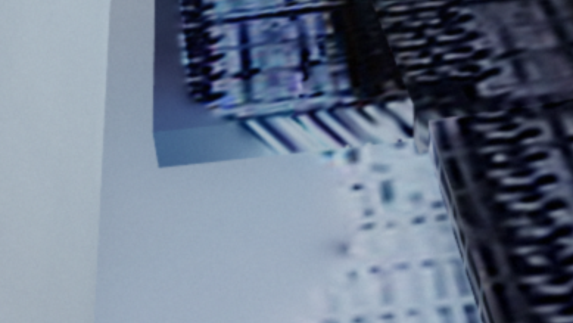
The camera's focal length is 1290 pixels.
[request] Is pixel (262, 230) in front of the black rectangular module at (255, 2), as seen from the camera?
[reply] yes
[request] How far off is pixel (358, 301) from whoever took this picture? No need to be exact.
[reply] 0.37 metres
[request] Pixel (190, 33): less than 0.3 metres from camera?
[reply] no
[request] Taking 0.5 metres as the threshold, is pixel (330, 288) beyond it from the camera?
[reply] no
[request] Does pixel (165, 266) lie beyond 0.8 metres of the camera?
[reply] no
